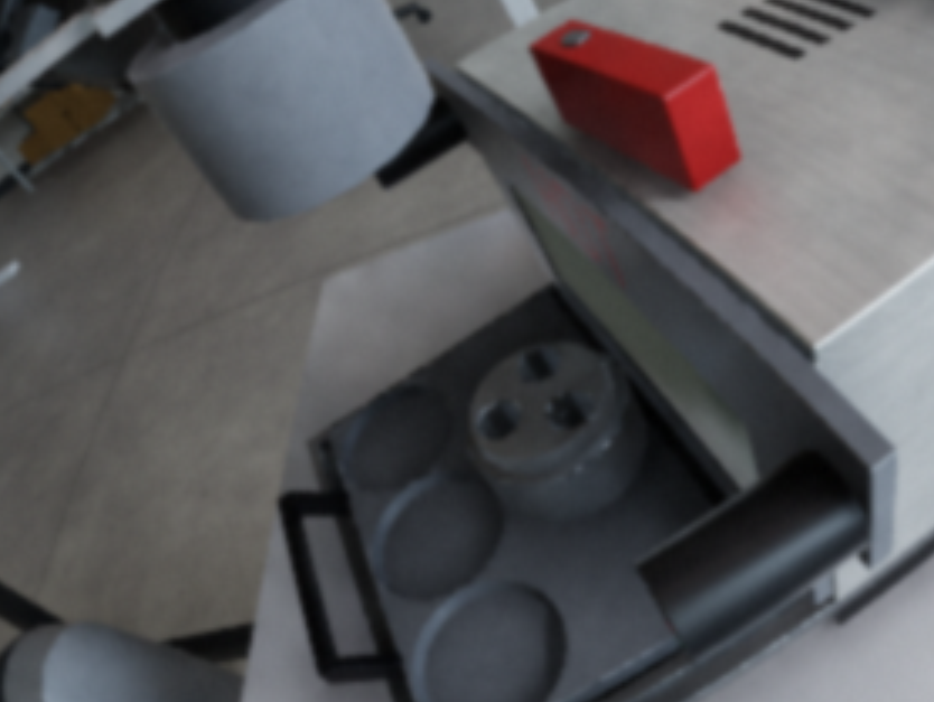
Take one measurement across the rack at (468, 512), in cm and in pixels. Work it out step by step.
Physical size ≈ 11.2 cm
Opposite edges: (312, 660), (661, 438)
Size in pixels = √((661 − 312)² + (660 − 438)²) = 414 px
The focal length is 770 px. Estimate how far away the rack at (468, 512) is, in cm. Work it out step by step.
Distance from the camera = focal length × physical size / size in pixels = 770 × 11.2 / 414 = 20.8 cm
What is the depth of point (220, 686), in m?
0.480
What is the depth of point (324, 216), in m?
2.074
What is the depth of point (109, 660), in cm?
43.5
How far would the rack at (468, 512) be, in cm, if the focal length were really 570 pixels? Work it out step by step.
Distance from the camera = focal length × physical size / size in pixels = 570 × 11.2 / 414 = 15.4 cm
